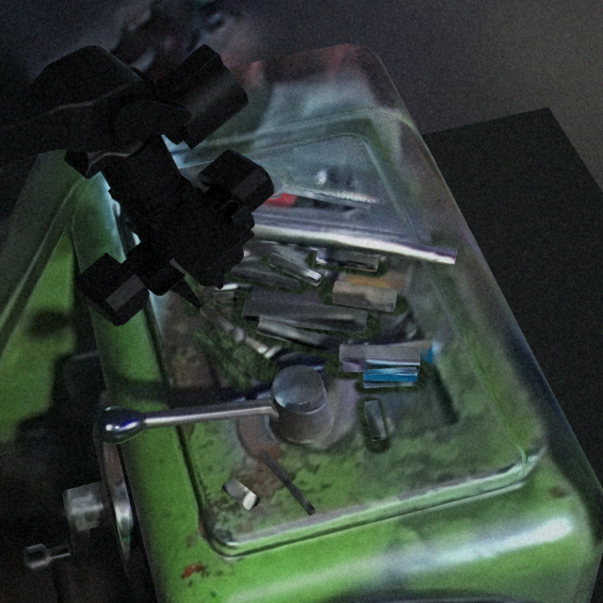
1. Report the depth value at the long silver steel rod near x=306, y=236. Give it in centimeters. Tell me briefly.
Maybe 131.0 cm.
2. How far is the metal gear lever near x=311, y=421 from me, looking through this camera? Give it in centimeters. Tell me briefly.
Around 115.1 cm.
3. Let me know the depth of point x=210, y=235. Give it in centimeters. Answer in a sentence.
The camera is 110.1 cm from point x=210, y=235.
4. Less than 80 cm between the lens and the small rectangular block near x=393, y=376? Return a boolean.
False
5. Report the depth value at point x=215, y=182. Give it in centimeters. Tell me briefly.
Maybe 116.9 cm.
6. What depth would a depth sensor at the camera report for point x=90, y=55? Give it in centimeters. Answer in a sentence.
That's 102.7 cm.
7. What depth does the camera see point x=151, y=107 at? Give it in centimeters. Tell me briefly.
Depth: 102.3 cm.
